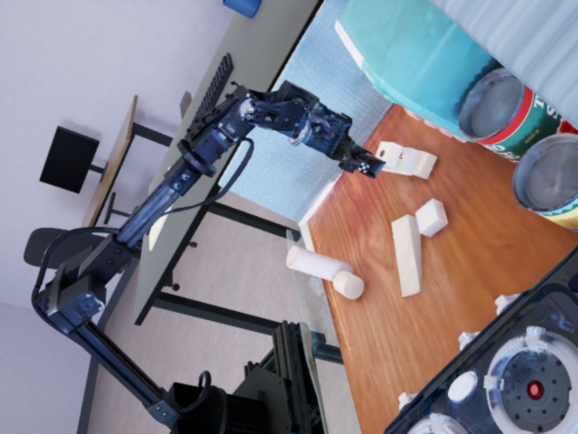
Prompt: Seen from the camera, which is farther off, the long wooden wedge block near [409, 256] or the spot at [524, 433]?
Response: The long wooden wedge block near [409, 256].

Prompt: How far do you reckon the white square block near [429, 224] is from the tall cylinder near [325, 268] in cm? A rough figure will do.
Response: 16 cm.

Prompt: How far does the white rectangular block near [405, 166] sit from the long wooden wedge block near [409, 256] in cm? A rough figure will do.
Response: 11 cm.

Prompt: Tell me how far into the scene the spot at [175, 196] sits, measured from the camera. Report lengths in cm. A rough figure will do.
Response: 53 cm.

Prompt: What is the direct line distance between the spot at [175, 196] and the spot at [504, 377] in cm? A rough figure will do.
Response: 35 cm.

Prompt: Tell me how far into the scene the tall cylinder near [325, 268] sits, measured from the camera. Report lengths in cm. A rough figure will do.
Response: 67 cm.

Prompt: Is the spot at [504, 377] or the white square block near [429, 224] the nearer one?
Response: The spot at [504, 377].

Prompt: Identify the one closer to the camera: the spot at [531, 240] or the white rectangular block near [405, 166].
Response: The spot at [531, 240].

